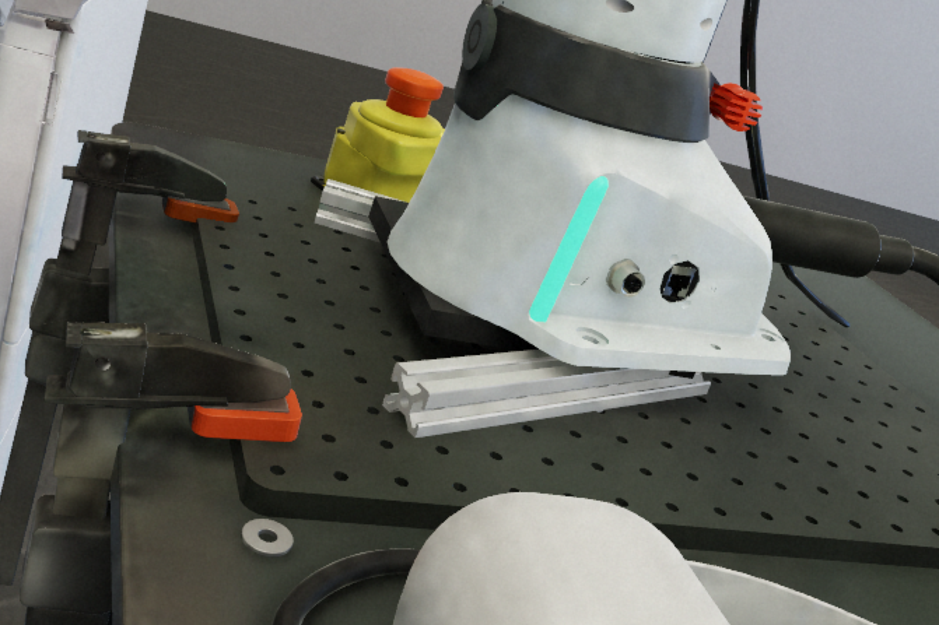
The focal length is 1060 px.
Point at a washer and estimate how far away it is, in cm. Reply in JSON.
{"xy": [281, 536], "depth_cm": 38.4}
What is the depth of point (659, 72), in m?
0.488
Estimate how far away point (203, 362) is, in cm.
40.9
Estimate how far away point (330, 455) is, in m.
0.424
